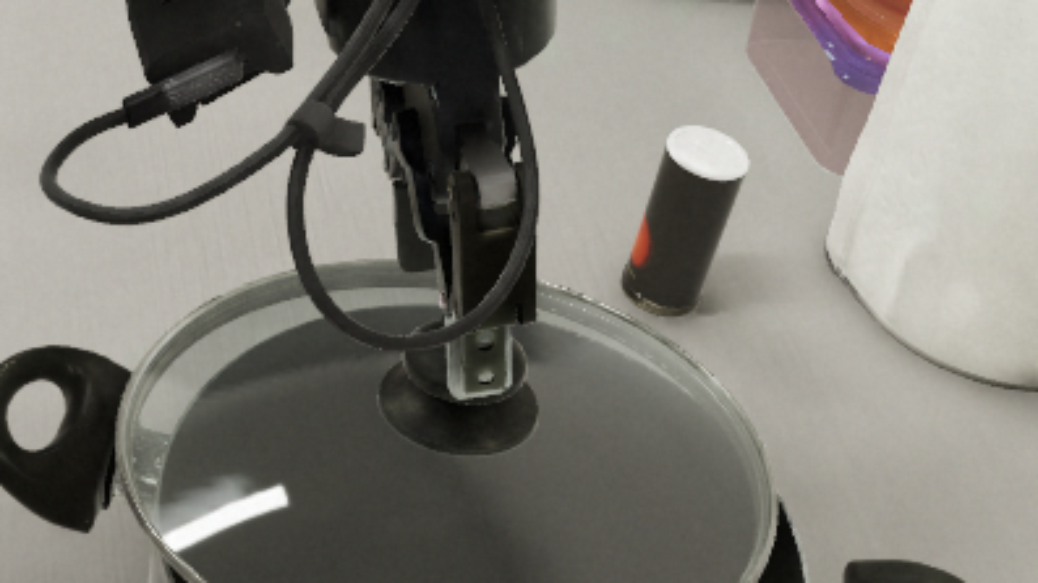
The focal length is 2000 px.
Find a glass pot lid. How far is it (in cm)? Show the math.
Pixel: (322, 524)
Edge pixels: (118, 471), (775, 498)
Apparent size = sqrt((775 - 118)**2 + (498 - 471)**2) = 658 px
True size ~ 23.9 cm
Depth = focal length * true size / apparent size = 2000 * 23.9 / 658 = 72.6 cm
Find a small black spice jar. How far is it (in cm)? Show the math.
Pixel: (660, 252)
Edge pixels: (640, 223), (716, 251)
Apparent size = sqrt((716 - 640)**2 + (251 - 223)**2) = 81 px
True size ~ 3.9 cm
Depth = focal length * true size / apparent size = 2000 * 3.9 / 81 = 96.3 cm
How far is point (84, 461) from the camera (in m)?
0.715
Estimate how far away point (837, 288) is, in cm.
104.5
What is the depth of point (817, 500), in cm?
92.0
